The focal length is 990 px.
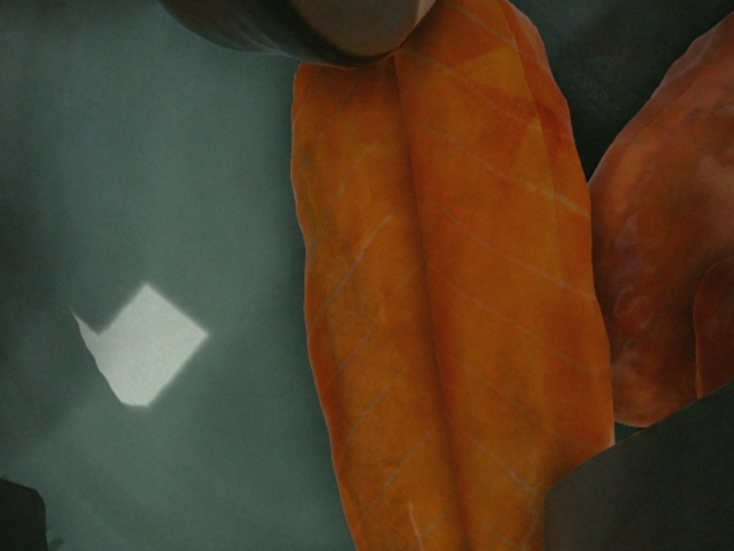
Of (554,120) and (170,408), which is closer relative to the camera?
(554,120)

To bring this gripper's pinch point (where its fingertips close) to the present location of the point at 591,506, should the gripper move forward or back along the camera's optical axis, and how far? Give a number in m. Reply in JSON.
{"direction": "back", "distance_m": 0.021}

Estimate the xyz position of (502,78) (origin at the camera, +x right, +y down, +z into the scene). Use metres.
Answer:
(0.015, -0.022, 0.112)

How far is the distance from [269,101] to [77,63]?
0.091ft

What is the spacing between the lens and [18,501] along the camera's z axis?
0.10 metres

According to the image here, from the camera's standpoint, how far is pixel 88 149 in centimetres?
14.0

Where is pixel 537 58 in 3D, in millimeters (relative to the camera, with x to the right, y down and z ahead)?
(20, -25, 116)

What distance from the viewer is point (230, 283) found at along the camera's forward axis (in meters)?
0.14

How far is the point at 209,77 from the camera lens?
139 millimetres

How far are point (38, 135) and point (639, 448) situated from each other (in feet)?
0.34

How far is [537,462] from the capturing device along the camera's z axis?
10.4 centimetres

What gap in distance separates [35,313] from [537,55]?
0.253 ft

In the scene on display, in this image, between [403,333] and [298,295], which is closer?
[403,333]

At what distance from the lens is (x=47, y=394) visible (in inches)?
5.45

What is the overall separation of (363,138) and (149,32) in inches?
1.60

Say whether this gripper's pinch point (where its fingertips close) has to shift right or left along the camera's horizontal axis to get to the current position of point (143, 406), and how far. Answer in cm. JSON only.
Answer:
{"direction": "left", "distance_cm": 2.2}

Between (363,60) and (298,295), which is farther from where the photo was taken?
(298,295)

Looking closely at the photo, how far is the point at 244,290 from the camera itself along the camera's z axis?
0.456 ft

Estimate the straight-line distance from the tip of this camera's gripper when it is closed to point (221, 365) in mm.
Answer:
44

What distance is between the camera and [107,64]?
14.0cm

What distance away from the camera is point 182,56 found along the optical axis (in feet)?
0.46

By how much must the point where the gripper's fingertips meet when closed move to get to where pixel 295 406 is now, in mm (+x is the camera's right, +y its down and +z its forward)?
(-1, 0, 41)

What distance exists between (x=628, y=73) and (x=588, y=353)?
1.93 inches

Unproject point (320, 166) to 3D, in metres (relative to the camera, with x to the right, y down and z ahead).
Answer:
(-0.006, -0.013, 0.122)
